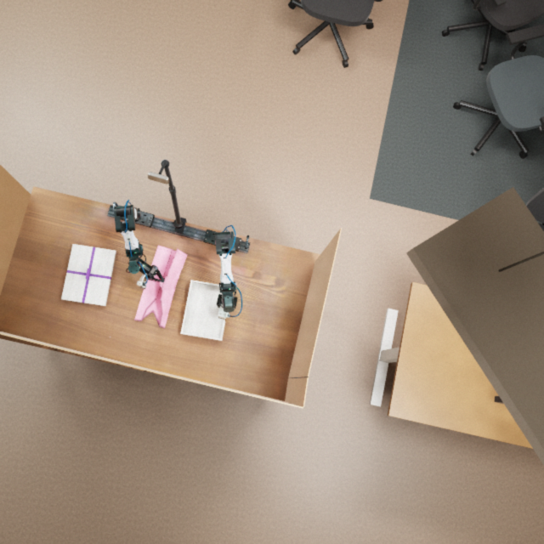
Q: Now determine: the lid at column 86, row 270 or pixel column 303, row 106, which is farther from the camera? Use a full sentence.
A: From the camera's viewpoint, the farther of the lid at column 86, row 270 and pixel column 303, row 106 is pixel column 303, row 106.
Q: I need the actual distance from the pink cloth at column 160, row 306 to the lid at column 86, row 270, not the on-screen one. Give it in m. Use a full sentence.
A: A string stretched from the pink cloth at column 160, row 306 to the lid at column 86, row 270 would measure 0.44 metres.
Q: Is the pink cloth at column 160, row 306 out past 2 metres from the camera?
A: yes
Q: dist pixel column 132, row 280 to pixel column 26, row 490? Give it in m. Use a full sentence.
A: A string stretched from pixel column 132, row 280 to pixel column 26, row 490 would measure 1.57 metres.
